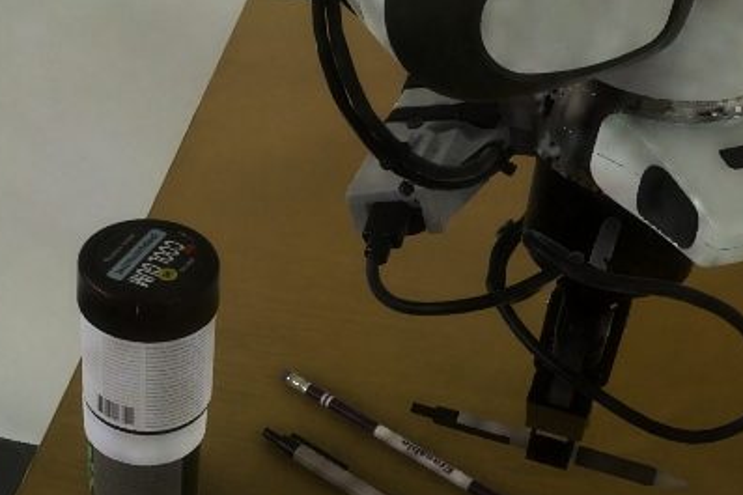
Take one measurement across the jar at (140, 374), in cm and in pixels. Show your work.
Physical size ≈ 6.1 cm
Opposite edges: (82, 372), (212, 378)
Apparent size = √((212 - 82)² + (378 - 372)²) = 130 px
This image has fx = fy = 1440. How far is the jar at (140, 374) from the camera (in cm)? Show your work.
Distance = focal length · physical size / apparent size = 1440 · 6.1 / 130 = 67.6 cm
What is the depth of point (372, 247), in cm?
55.2
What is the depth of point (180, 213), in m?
0.95
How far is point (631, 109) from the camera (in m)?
0.54
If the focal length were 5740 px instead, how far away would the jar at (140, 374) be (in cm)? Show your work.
Distance = focal length · physical size / apparent size = 5740 · 6.1 / 130 = 269.3 cm
